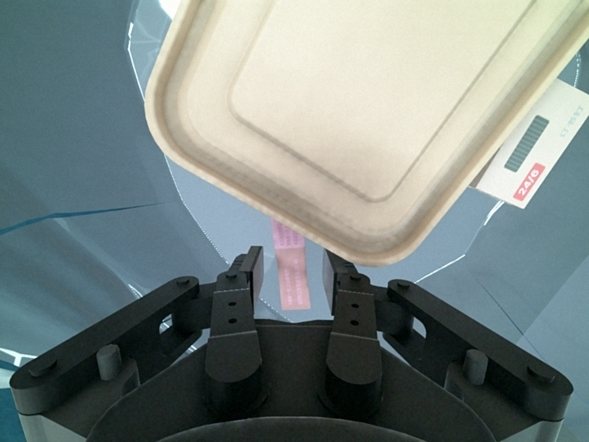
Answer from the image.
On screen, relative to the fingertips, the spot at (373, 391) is lower.
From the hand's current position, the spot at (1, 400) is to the left.
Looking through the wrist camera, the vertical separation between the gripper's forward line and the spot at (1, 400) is 11 cm down.
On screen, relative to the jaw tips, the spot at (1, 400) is lower.
